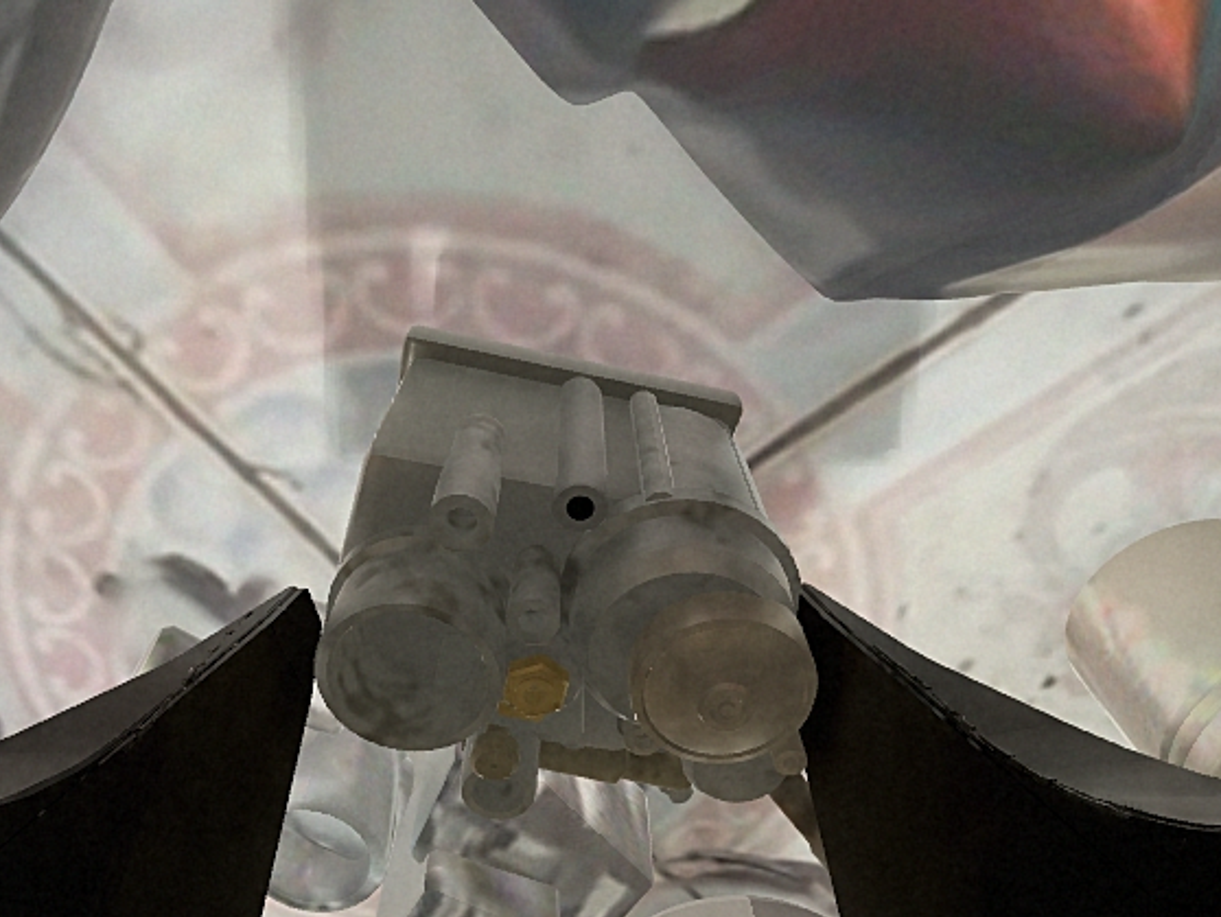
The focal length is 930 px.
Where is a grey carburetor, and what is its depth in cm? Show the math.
Position in the image: (469, 528)
Endpoints: (341, 547), (809, 646)
Apparent size = √((809 − 341)² + (646 − 547)²) = 478 px
Real size ≈ 6.9 cm
Distance = focal length × real size / apparent size = 930 × 6.9 / 478 = 13.4 cm
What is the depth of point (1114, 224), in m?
0.120
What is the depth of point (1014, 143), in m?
0.098
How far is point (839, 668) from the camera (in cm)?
12.3
